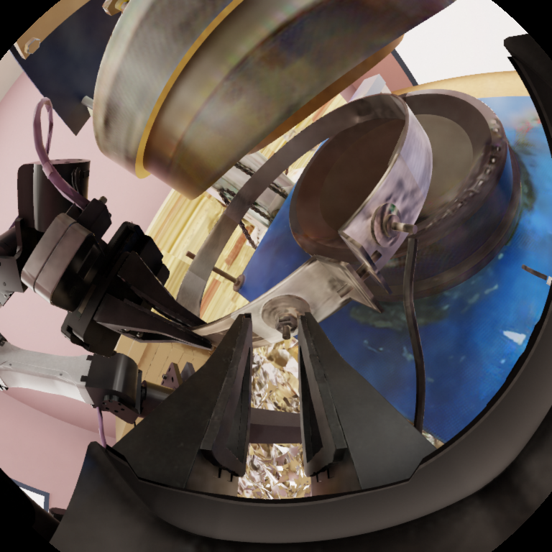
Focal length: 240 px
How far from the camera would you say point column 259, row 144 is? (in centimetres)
About 14.0 cm.
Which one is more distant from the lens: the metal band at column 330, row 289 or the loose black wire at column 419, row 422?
The metal band.
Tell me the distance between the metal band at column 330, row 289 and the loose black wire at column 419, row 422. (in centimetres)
About 6.7 cm.
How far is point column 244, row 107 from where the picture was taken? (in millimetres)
About 69 mm.
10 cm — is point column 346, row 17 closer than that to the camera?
Yes.
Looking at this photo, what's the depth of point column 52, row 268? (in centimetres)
About 7.7 cm.
